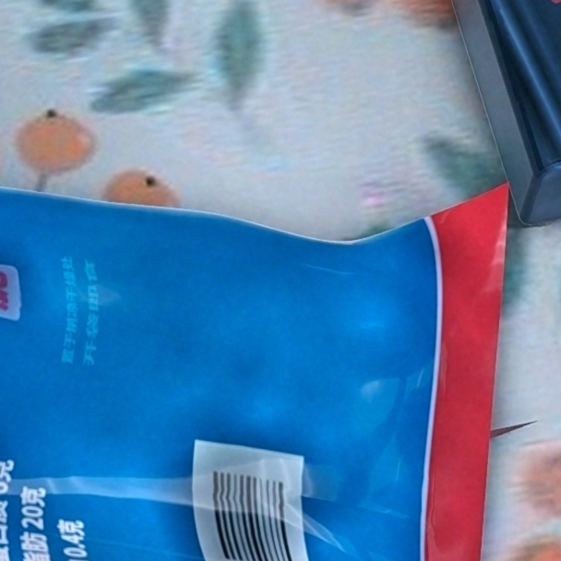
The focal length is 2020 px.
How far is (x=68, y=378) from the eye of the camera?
1.673ft

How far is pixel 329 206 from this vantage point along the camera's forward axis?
562 millimetres

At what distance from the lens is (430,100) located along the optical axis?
0.57m

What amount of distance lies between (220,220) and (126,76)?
69mm

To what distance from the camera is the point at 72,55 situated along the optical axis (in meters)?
0.58

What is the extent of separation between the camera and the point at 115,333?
1.687 ft

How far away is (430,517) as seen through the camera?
513mm

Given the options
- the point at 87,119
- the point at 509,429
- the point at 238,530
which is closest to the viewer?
the point at 238,530

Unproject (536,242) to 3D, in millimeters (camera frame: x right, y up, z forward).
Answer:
(71, 11, 558)

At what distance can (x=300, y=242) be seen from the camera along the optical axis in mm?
528

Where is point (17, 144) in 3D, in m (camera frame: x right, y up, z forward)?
(-0.074, 0.038, 0.567)

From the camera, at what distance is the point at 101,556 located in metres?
0.50

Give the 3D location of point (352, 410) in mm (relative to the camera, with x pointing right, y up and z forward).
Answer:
(18, -33, 510)

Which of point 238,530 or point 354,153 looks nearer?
point 238,530

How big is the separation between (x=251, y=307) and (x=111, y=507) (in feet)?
0.20

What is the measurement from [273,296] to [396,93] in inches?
3.48

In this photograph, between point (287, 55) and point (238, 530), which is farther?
point (287, 55)

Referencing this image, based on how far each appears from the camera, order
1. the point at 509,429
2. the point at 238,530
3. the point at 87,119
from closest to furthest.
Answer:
the point at 238,530, the point at 509,429, the point at 87,119

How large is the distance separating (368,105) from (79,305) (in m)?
0.11

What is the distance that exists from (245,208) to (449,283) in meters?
0.07

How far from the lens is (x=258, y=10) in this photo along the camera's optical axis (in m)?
0.58

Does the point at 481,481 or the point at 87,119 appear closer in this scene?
the point at 481,481
